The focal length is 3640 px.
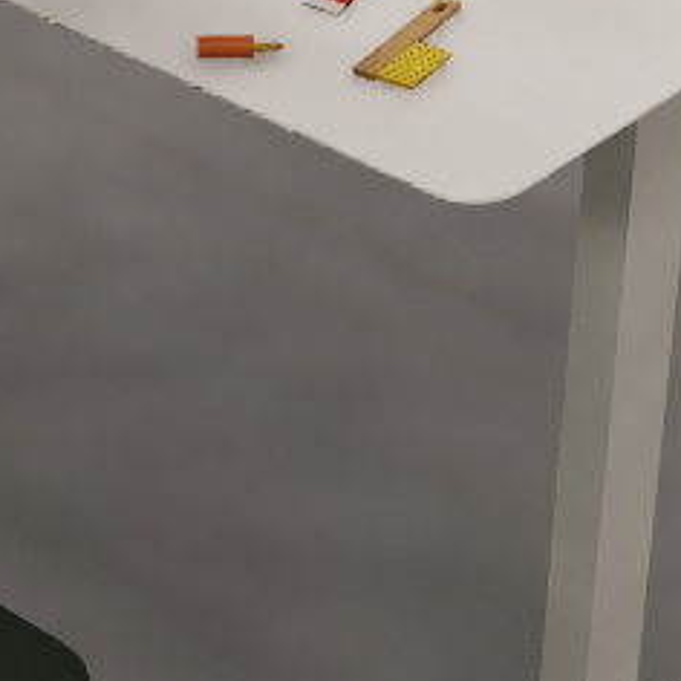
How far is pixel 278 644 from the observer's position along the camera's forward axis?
120.53 inches

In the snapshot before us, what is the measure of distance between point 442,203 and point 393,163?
1.482m

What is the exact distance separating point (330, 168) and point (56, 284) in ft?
1.163

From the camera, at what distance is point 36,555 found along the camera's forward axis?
10.338 feet

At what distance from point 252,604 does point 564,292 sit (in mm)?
589

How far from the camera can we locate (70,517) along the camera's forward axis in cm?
319.9

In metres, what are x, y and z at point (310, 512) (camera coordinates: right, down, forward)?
(-0.027, 0.152, 3.221)

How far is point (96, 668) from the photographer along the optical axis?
3.025 metres

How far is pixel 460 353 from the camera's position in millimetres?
3443

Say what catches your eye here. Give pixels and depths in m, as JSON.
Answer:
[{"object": "brush", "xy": [405, 70], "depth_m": 2.272}]

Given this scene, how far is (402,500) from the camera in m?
3.242

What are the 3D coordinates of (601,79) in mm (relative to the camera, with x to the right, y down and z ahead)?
(163, -163, 2282)

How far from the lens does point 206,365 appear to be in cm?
340.9

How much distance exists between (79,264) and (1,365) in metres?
0.191

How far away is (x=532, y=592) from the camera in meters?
3.137
